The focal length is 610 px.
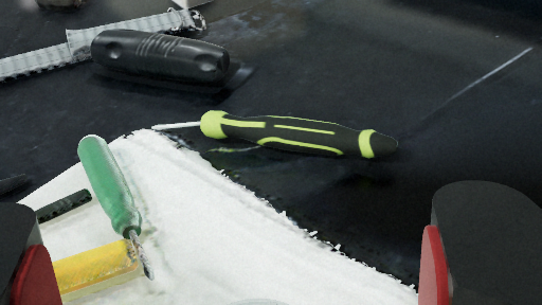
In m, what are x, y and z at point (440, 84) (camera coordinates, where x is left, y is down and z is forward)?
(-0.088, -0.035, 0.316)

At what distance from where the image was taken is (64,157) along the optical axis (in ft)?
0.936

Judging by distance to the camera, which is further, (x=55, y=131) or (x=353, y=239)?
(x=55, y=131)

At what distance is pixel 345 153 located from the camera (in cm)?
26.6

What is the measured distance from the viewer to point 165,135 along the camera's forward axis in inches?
11.60

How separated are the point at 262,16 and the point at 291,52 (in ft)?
0.167

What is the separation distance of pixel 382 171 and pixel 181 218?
0.290 feet

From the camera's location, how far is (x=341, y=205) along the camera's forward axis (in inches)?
9.83

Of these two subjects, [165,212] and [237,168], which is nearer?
[165,212]

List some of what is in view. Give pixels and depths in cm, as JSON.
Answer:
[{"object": "green screwdriver", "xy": [114, 199], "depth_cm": 23.5}, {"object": "yellow screwdriver", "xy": [118, 265], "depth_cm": 21.4}, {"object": "thin black screwdriver", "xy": [6, 185], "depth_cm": 26.4}, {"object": "black grooved cylinder", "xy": [119, 43], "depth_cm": 32.9}, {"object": "small black screwdriver", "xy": [74, 202], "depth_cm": 24.7}]

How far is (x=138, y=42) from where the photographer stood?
1.071 ft

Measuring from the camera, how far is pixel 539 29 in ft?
1.167

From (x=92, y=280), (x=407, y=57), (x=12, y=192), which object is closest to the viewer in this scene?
(x=92, y=280)

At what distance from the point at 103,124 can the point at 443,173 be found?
16.4 centimetres

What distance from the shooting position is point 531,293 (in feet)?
0.416

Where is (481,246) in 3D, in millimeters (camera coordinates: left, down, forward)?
(-49, 22, 142)

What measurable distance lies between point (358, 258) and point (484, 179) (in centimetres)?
7.1

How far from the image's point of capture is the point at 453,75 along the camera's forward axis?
0.322m
